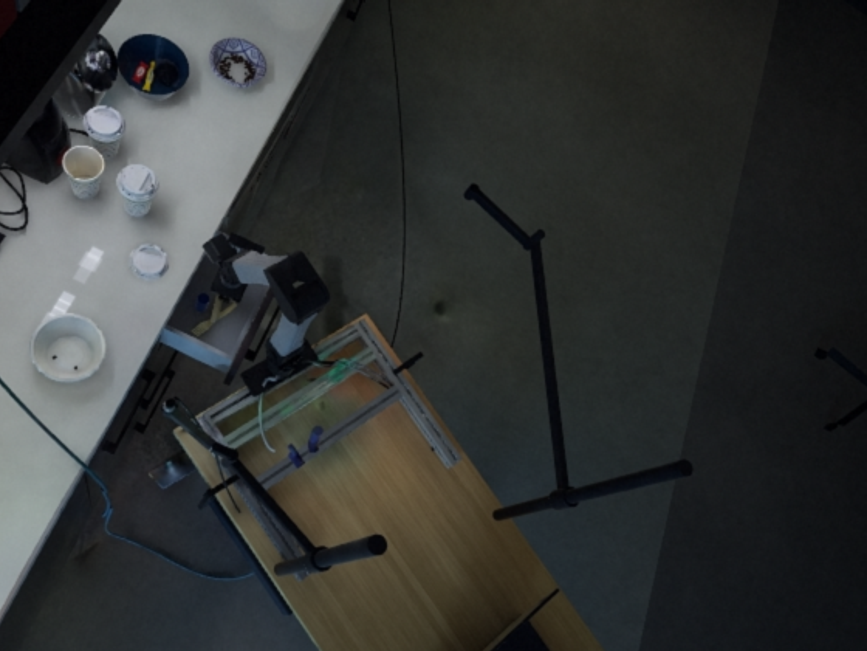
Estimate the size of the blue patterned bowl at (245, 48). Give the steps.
Actual size ≈ 14.7 cm
Opposite edges: (217, 41), (257, 81)
Size in the image = sqrt((257 - 217)^2 + (81 - 41)^2) = 57 px
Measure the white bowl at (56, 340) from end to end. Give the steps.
Actual size ≈ 15.7 cm
Opposite edges: (67, 313), (67, 382)
Size in the image = 382 - 313 = 69 px
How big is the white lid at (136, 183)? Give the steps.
Actual size ≈ 9.0 cm
Opposite edges: (124, 196), (151, 169)
Size in the image = sqrt((151 - 124)^2 + (196 - 169)^2) = 38 px
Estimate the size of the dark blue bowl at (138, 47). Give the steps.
Actual size ≈ 16.0 cm
Opposite edges: (127, 83), (177, 45)
Size in the image = sqrt((177 - 127)^2 + (83 - 45)^2) = 63 px
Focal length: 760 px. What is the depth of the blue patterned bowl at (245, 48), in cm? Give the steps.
Distance from the camera = focal length * actual size / size in the image = 760 * 14.7 / 57 = 196.0 cm
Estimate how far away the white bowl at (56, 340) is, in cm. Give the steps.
Distance from the camera = focal length * actual size / size in the image = 760 * 15.7 / 69 = 172.9 cm
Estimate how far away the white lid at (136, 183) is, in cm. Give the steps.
Distance from the camera = focal length * actual size / size in the image = 760 * 9.0 / 38 = 180.0 cm
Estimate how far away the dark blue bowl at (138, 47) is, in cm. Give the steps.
Distance from the camera = focal length * actual size / size in the image = 760 * 16.0 / 63 = 193.0 cm
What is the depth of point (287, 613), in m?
2.365
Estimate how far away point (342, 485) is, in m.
1.926
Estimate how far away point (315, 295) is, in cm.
156.0
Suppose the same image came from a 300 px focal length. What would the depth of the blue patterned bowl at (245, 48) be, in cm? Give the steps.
Distance from the camera = focal length * actual size / size in the image = 300 * 14.7 / 57 = 77.4 cm
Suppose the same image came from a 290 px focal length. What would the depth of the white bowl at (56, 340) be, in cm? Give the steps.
Distance from the camera = focal length * actual size / size in the image = 290 * 15.7 / 69 = 66.0 cm
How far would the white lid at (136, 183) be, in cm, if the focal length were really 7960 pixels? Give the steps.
Distance from the camera = focal length * actual size / size in the image = 7960 * 9.0 / 38 = 1885.3 cm
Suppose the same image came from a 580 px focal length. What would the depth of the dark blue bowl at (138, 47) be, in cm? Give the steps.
Distance from the camera = focal length * actual size / size in the image = 580 * 16.0 / 63 = 147.3 cm
